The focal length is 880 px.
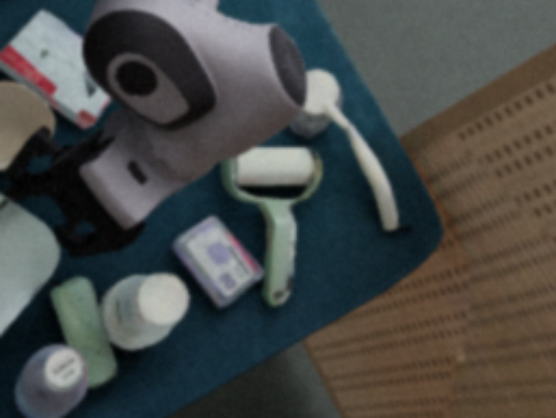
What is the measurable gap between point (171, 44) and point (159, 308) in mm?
303

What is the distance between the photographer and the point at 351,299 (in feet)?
3.468

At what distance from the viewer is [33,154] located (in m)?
0.800

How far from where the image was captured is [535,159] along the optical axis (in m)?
1.036

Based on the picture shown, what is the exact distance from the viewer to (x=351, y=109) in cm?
113.4

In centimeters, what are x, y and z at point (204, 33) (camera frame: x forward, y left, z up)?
(65.5, 5.6, 13.2)

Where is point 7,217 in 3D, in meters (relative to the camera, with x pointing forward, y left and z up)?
(0.827, 0.254, -0.007)

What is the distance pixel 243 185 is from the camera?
104.4 cm

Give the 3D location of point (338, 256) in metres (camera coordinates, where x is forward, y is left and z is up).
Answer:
(1.066, -0.072, -0.055)

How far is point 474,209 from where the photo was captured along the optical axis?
1169 millimetres

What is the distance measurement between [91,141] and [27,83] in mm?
233

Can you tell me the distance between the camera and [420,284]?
1350 millimetres

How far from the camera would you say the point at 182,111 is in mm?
672

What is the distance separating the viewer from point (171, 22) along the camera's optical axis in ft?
2.098

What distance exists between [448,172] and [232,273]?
357 mm
